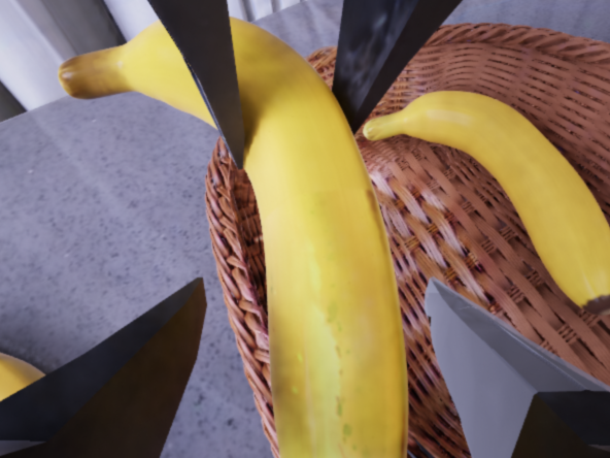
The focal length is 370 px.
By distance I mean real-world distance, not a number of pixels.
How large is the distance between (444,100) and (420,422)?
21.3cm

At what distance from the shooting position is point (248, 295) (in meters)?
0.17

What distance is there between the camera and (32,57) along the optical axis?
0.45 m

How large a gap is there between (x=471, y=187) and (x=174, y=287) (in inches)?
8.90

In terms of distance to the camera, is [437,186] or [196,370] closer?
[196,370]

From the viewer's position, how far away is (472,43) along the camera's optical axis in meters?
0.29

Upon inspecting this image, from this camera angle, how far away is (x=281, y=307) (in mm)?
98

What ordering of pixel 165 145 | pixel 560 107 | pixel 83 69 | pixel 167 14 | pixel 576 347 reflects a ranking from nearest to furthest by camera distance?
pixel 167 14 → pixel 83 69 → pixel 576 347 → pixel 560 107 → pixel 165 145

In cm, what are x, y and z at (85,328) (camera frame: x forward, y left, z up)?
(25.9, 15.0, -6.8)

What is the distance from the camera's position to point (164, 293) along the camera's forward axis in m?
0.27

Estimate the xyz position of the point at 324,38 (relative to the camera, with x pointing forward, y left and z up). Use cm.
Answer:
(46.6, -2.4, 23.8)

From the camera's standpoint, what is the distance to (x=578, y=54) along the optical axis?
250 millimetres

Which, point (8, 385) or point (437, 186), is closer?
point (8, 385)

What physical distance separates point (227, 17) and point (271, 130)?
0.04m

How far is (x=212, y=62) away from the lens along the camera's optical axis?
3.61 inches

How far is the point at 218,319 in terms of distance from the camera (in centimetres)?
24.6

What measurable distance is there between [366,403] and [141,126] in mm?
405
